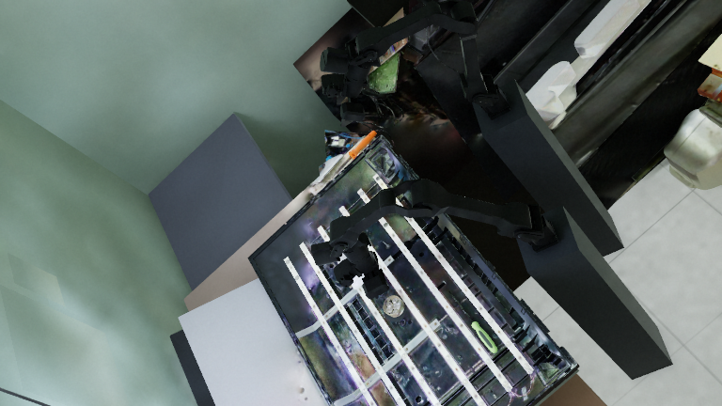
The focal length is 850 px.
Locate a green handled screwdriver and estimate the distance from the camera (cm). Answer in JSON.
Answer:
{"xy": [489, 344], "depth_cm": 208.2}

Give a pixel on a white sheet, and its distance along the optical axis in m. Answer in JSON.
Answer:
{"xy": [240, 362], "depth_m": 2.389}

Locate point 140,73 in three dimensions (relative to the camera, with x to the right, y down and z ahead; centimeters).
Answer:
(-80.2, -47.0, 310.5)

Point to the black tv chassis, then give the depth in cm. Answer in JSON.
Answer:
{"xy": [467, 257], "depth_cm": 225.8}

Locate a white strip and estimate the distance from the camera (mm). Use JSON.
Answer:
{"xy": [429, 243], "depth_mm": 2336}

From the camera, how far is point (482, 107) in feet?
7.882

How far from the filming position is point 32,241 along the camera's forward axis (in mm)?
2344

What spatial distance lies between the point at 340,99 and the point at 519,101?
50.4 centimetres

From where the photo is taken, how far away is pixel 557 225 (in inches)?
84.95

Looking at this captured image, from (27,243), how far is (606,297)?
1.574 meters

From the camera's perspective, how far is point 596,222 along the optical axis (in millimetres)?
2858

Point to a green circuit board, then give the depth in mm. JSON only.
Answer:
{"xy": [381, 79], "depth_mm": 3002}

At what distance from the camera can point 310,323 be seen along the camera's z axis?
2432 millimetres

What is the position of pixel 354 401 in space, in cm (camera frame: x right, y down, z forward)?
(-1.6, 51.9, 223.0)

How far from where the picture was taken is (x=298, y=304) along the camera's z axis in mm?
2488

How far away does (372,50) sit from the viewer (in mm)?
2139

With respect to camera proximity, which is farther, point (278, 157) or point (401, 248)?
point (278, 157)

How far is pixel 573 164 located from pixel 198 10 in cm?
142.2

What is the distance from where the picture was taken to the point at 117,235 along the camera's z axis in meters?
2.868

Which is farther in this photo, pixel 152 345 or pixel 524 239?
pixel 152 345

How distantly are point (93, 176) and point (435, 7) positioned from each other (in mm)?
1579
